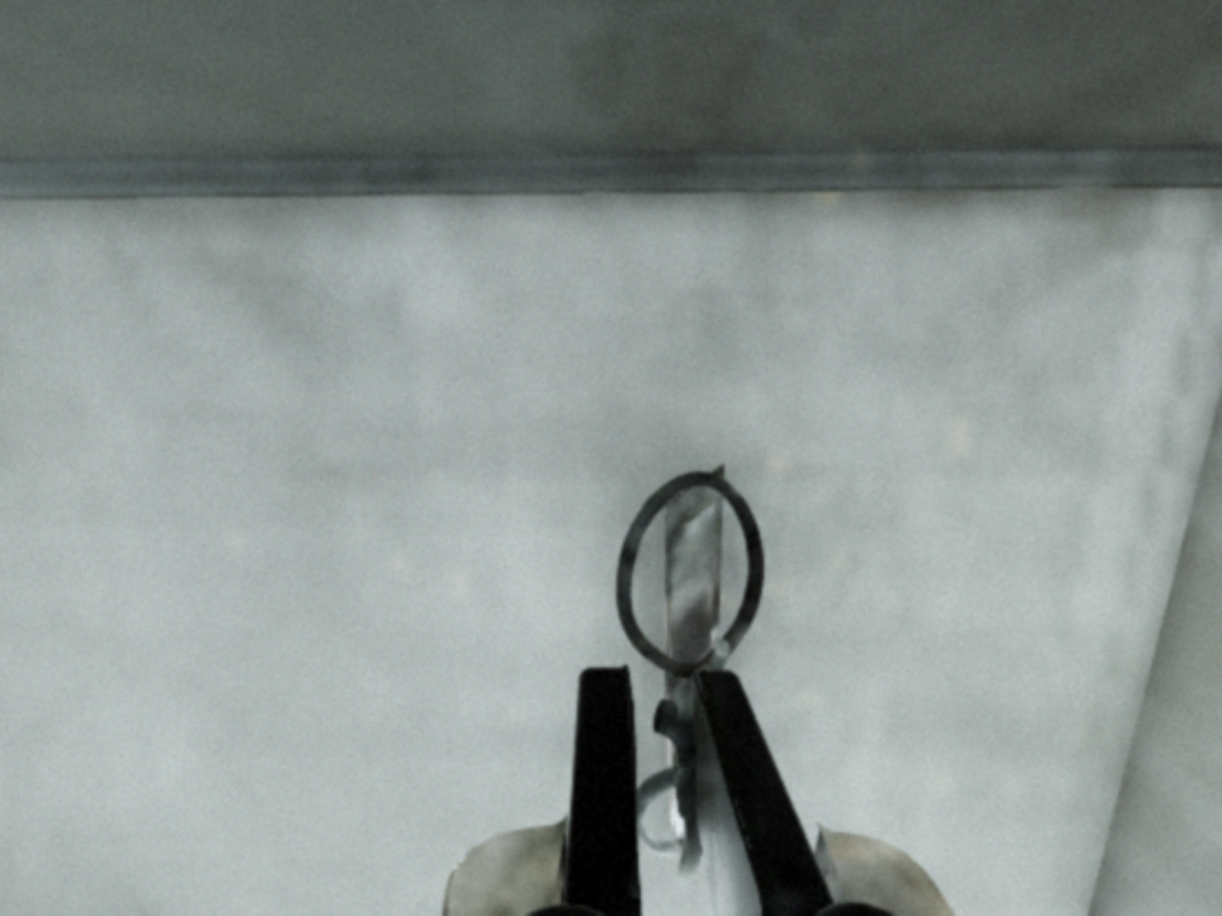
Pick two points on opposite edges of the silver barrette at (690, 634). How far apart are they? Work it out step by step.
Real size ≈ 6.1 cm
Endpoints: (690, 471), (690, 884)
Size in the image = 884 - 471 = 413 px
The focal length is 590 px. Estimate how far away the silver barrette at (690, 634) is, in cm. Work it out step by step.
Distance = focal length · real size / size in the image = 590 · 6.1 / 413 = 8.7 cm
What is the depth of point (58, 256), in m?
0.108
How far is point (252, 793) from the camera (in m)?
0.137
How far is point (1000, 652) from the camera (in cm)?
12.8
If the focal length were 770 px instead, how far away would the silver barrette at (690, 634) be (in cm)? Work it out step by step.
Distance = focal length · real size / size in the image = 770 · 6.1 / 413 = 11.4 cm
